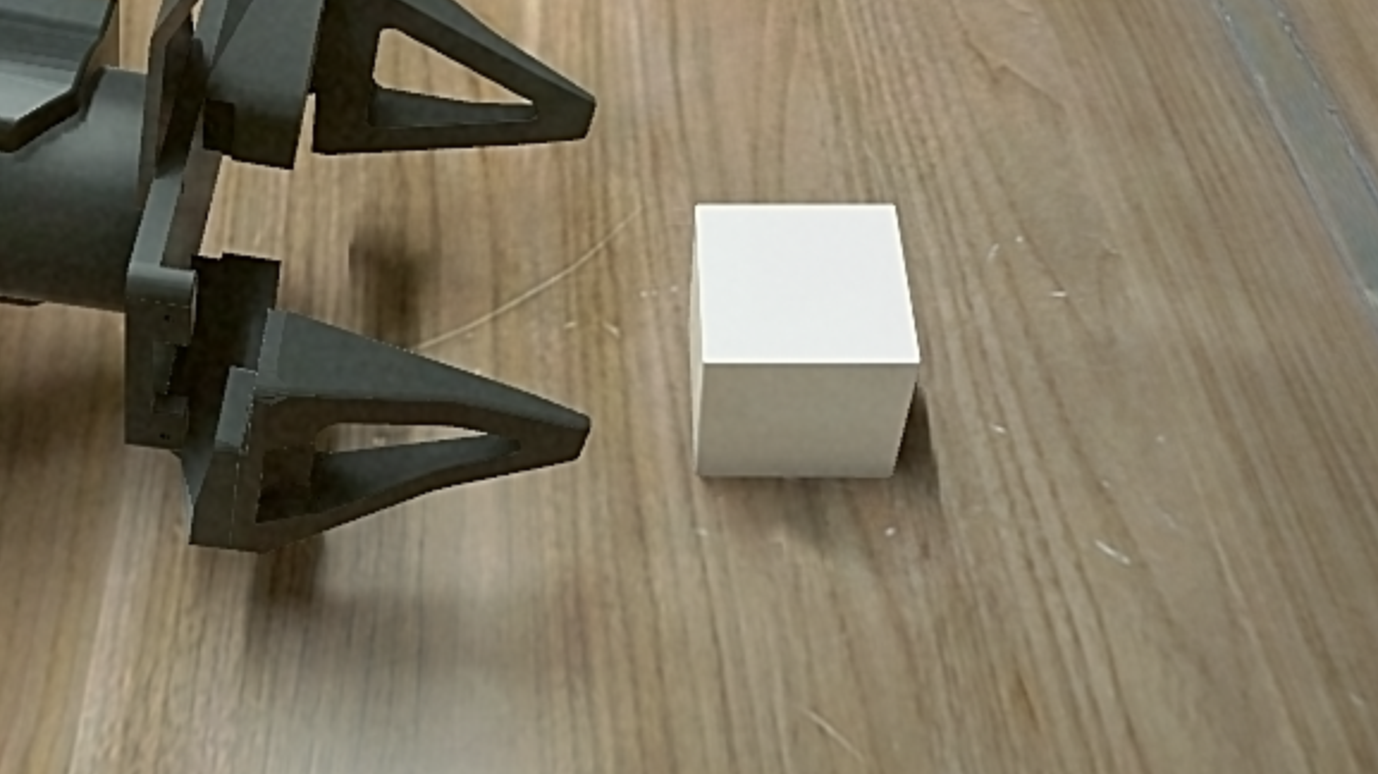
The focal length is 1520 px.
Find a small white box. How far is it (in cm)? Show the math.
Location: (796, 302)
Opposite edges: (804, 206), (804, 477)
Size in pixels = 477 − 206 = 271 px
True size ≈ 7.1 cm
Distance from the camera = focal length × true size / size in pixels = 1520 × 7.1 / 271 = 39.8 cm
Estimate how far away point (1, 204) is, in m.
0.328
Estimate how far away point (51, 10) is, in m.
0.352
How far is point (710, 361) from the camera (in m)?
0.362
